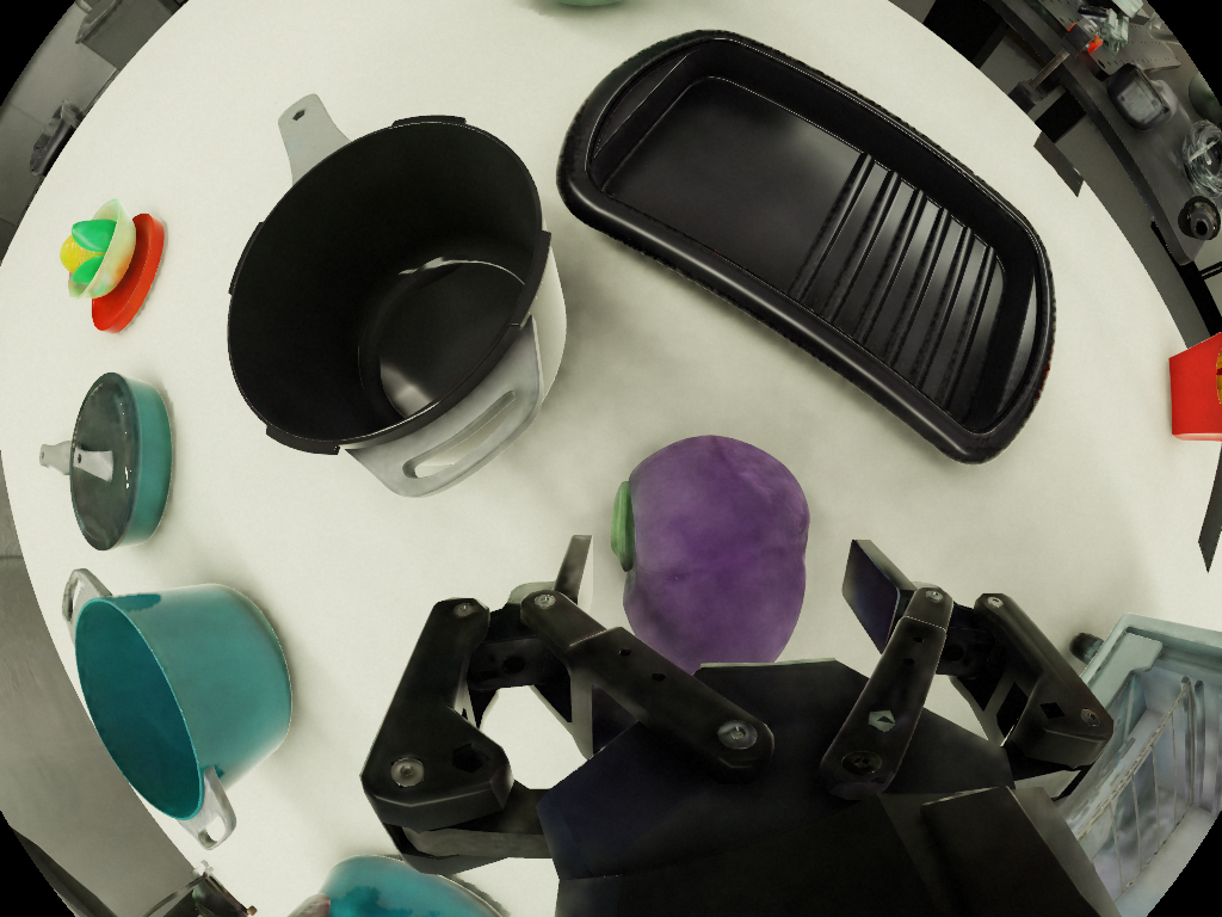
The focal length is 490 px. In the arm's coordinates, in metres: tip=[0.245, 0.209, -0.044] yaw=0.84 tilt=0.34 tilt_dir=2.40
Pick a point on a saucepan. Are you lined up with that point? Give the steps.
Saucepan: at (448, 293)
Spot straight below the gripper: (704, 537)
Gap right in the image: about -0.117 m
Gap up in the image: about 0.106 m
Image right, in the arm's axes = (cos(yaw), sin(yaw)) = (cos(0.84), sin(0.84)) = (0.667, 0.745)
Image up, in the arm's axes = (-sin(yaw), cos(yaw)) = (-0.745, 0.667)
Move = gap right * image right + gap up * image up = -0.117 * (0.667, 0.745) + 0.106 * (-0.745, 0.667) = (-0.157, -0.016) m
New position = tip + move = (0.245, 0.209) + (-0.157, -0.016) = (0.088, 0.193) m
Distance to move = sqrt((-0.157)^2 + (-0.016)^2) = 0.158 m
Lined up (within 0.02 m)? 0.158 >= 0.02, so no
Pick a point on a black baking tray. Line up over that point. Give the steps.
Black baking tray: at (752, 179)
Spot straight below the gripper: (704, 537)
Gap right in the image: about 0.025 m
Gap up in the image: about 0.169 m
Image right, in the arm's axes = (cos(yaw), sin(yaw)) = (cos(0.84), sin(0.84)) = (0.667, 0.745)
Image up, in the arm's axes = (-sin(yaw), cos(yaw)) = (-0.745, 0.667)
Move = gap right * image right + gap up * image up = 0.025 * (0.667, 0.745) + 0.169 * (-0.745, 0.667) = (-0.109, 0.131) m
New position = tip + move = (0.245, 0.209) + (-0.109, 0.131) = (0.136, 0.340) m
Distance to move = sqrt((-0.109)^2 + 0.131^2) = 0.170 m
Lined up to begin with (within 0.02 m)? 0.170 >= 0.02, so no
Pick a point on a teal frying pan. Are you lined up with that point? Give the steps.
Teal frying pan: at (140, 529)
Spot straight below the gripper: (704, 537)
Gap right in the image: about -0.323 m
Gap up in the image: about -0.019 m
Image right, in the arm's axes = (cos(yaw), sin(yaw)) = (cos(0.84), sin(0.84)) = (0.667, 0.745)
Image up, in the arm's axes = (-sin(yaw), cos(yaw)) = (-0.745, 0.667)
Move = gap right * image right + gap up * image up = -0.323 * (0.667, 0.745) + (-0.019) * (-0.745, 0.667) = (-0.201, -0.253) m
New position = tip + move = (0.245, 0.209) + (-0.201, -0.253) = (0.044, -0.044) m
Distance to move = sqrt((-0.201)^2 + (-0.253)^2) = 0.323 m
Lined up (within 0.02 m)? 0.323 >= 0.02, so no
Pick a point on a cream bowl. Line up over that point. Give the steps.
Cream bowl: at (109, 271)
Spot straight below the gripper: (704, 537)
Gap right in the image: about -0.398 m
Gap up in the image: about 0.153 m
Image right, in the arm's axes = (cos(yaw), sin(yaw)) = (cos(0.84), sin(0.84)) = (0.667, 0.745)
Image up, in the arm's axes = (-sin(yaw), cos(yaw)) = (-0.745, 0.667)
Move = gap right * image right + gap up * image up = -0.398 * (0.667, 0.745) + 0.153 * (-0.745, 0.667) = (-0.379, -0.194) m
New position = tip + move = (0.245, 0.209) + (-0.379, -0.194) = (-0.134, 0.015) m
Distance to move = sqrt((-0.379)^2 + (-0.194)^2) = 0.426 m
Lined up to begin with (within 0.02 m)? 0.426 >= 0.02, so no
